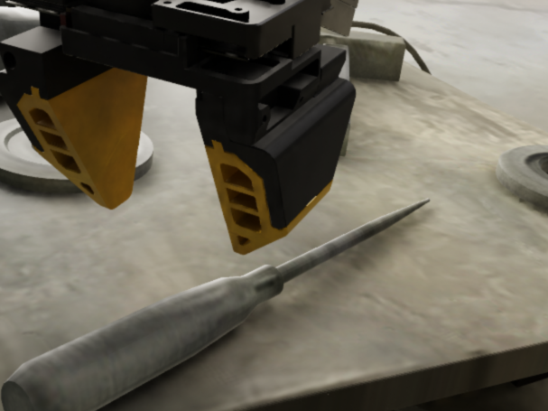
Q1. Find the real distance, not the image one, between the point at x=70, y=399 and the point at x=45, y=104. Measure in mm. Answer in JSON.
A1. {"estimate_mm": 100}

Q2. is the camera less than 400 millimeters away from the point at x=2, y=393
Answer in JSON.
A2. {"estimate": true}

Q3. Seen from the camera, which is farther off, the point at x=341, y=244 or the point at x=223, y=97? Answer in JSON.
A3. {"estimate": "point at x=341, y=244"}

